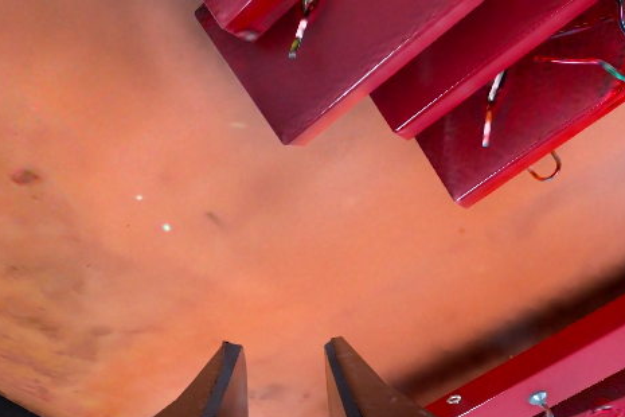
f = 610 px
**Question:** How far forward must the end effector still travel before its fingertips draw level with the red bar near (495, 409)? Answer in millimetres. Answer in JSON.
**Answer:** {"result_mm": 65}

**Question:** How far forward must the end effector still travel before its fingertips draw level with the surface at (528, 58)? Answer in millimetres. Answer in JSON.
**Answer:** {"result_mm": 81}

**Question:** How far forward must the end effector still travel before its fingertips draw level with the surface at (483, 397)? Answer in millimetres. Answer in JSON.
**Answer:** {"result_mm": 68}

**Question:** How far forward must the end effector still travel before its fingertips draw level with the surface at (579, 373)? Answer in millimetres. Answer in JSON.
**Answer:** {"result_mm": 75}

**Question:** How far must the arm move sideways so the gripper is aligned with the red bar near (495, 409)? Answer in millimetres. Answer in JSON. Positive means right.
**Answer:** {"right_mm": 117}

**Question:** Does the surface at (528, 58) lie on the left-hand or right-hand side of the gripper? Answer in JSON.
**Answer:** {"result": "right"}

